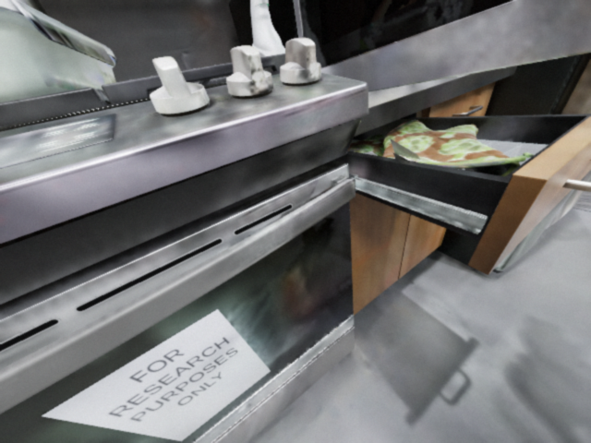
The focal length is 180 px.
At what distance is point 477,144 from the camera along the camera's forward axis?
0.272m

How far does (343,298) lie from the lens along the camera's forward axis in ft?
1.605

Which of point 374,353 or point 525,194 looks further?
point 374,353

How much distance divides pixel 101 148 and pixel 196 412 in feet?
1.638

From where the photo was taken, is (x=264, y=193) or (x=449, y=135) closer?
(x=264, y=193)

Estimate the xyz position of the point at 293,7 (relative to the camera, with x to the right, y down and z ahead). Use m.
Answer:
(-0.005, -0.438, 0.373)

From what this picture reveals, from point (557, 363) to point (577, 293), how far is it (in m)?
0.366

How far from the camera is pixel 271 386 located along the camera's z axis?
49.0 cm

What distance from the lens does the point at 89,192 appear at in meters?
0.129

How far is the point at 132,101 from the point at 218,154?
158 millimetres

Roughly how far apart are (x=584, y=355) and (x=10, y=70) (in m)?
1.431

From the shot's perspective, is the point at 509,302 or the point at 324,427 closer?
the point at 324,427

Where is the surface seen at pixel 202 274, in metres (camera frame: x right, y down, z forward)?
(-0.093, 0.053, 0.183)

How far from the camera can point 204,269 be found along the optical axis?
0.182 meters

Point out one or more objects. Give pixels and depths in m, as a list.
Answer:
- stove knob (307, 74): 0.208 m

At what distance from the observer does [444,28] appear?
230mm

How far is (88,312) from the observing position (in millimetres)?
194

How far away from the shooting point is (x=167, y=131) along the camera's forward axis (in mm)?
149
